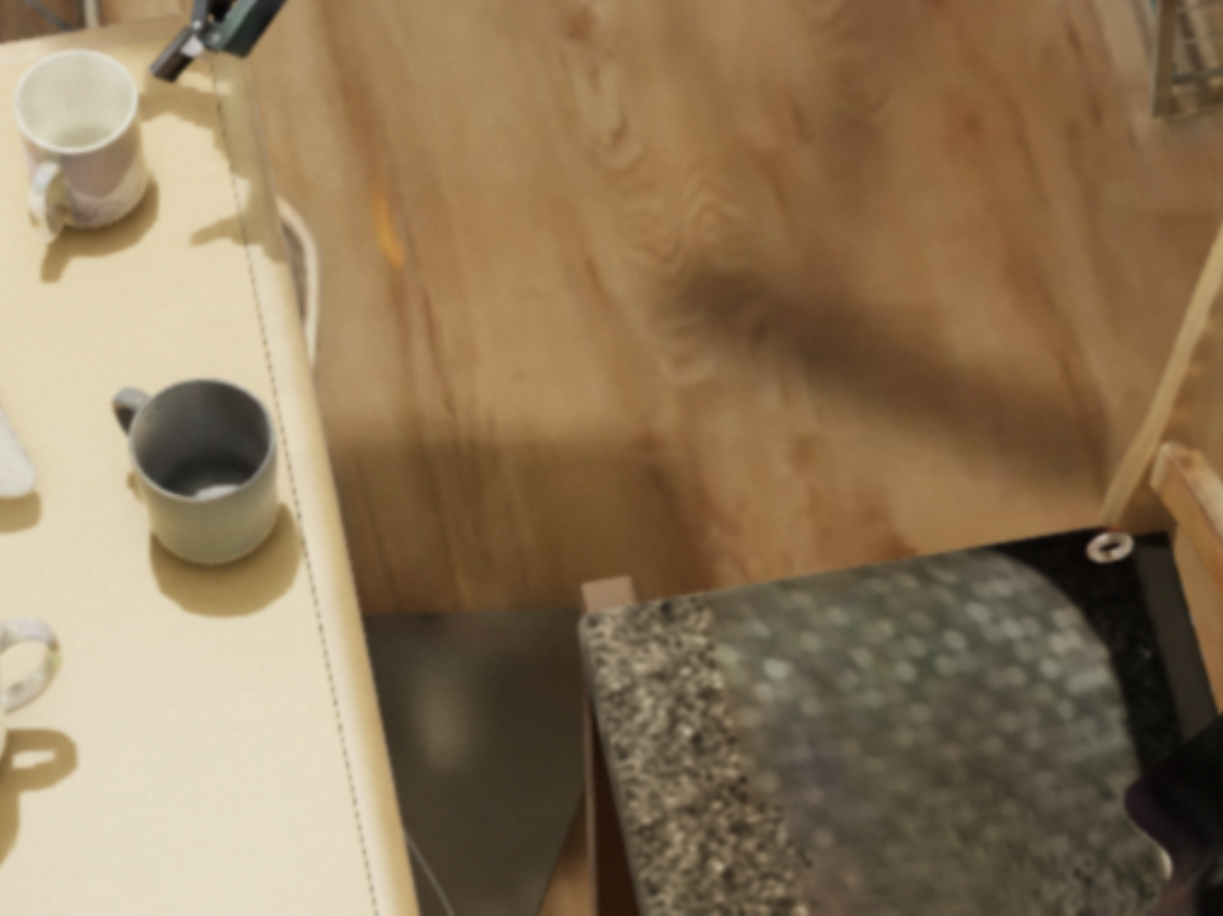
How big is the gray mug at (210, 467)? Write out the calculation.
Actual size ≈ 11.7 cm
Opposite edges: (181, 380), (240, 557)
Size in the image = √((240 - 181)² + (557 - 380)²) = 187 px
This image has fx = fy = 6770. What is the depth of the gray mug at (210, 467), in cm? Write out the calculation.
Distance = focal length × actual size / size in the image = 6770 × 11.7 / 187 = 423.6 cm
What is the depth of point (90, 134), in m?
4.356
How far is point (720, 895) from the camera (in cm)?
436.6
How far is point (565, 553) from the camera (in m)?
5.060
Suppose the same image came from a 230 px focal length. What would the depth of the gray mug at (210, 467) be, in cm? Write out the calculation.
Distance = focal length × actual size / size in the image = 230 × 11.7 / 187 = 14.4 cm
